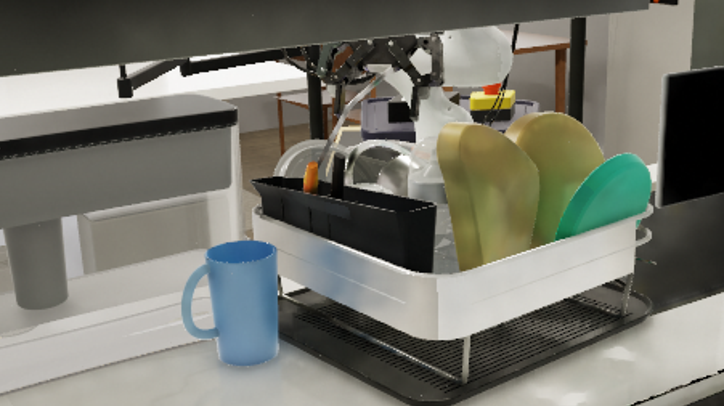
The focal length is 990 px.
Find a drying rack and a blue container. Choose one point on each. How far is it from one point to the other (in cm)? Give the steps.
Drying rack: at (503, 328), depth ≈ 109.1 cm
Blue container: at (249, 320), depth ≈ 101.7 cm
Gap across the image ≈ 27.1 cm
Depth gap = 109.1 − 101.7 = 7.4 cm
Straight-line distance = √(gap across the image² + depth gap²) = √(27.1² + 7.4²) = 28.1 cm
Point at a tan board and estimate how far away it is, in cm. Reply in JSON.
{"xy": [482, 156], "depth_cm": 99.5}
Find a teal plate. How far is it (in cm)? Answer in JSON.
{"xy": [614, 193], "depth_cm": 102.1}
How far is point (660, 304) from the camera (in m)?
1.770
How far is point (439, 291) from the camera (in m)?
0.908
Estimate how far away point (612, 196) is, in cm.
102.2
